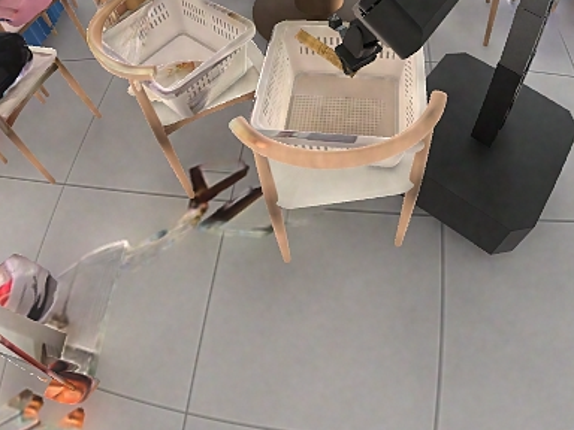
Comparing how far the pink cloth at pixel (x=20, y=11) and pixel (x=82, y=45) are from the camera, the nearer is the pink cloth at pixel (x=20, y=11).
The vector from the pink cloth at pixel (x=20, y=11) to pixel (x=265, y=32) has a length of 1.21 m.
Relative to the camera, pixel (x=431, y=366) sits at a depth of 1.29 m.
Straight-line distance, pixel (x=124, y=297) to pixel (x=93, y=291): 0.14 m.
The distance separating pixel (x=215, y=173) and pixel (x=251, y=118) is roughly 0.71 m.
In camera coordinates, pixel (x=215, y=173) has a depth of 1.70 m.
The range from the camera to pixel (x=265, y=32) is 2.00 m.
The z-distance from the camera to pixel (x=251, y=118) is 1.02 m.
